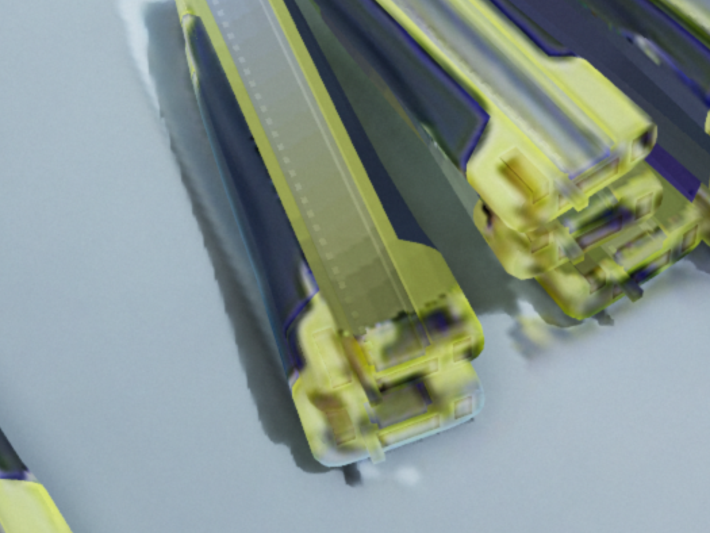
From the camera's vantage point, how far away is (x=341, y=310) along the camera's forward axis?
0.35 metres

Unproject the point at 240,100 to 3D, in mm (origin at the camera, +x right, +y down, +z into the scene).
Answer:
(-26, -38, 383)

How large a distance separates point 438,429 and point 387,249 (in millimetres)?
41

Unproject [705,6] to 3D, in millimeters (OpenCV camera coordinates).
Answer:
(77, -57, 374)

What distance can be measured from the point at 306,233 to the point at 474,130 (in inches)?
1.64

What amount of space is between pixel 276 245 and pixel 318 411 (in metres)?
0.04

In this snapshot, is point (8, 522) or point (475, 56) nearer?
point (8, 522)

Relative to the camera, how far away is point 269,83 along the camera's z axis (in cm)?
39.2

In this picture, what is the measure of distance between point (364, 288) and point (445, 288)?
18 millimetres

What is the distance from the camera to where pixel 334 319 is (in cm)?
34.8

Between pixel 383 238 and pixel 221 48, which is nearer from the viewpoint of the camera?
pixel 383 238

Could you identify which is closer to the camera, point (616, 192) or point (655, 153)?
point (616, 192)

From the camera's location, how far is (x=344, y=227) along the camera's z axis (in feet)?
1.20

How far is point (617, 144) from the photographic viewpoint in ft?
1.15

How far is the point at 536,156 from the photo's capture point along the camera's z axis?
0.35 m

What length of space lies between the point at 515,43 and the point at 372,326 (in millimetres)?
70

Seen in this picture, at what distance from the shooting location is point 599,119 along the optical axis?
1.155ft

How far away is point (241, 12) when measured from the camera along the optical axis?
40.5cm

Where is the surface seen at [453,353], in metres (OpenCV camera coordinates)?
(0.020, 0.018, 0.350)

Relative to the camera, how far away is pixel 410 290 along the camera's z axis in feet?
1.15

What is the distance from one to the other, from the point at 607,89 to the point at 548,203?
0.093 feet
